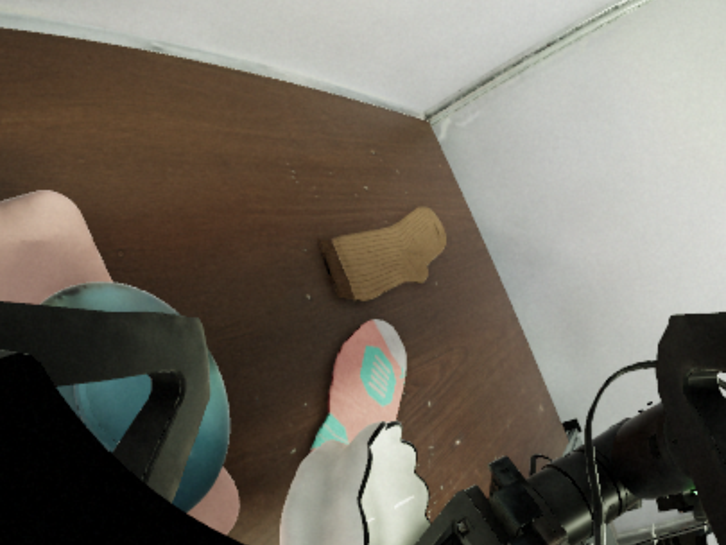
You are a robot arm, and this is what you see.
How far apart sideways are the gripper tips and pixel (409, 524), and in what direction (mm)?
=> Maybe 13 mm to the left.
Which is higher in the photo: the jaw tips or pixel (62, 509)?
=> In the photo, the jaw tips appear higher than pixel (62, 509).
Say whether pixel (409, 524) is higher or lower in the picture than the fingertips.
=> In the picture, pixel (409, 524) appears lower than the fingertips.
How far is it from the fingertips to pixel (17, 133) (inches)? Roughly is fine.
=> Distance is 15 in.
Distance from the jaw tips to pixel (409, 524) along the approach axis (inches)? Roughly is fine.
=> Looks like 5 in.
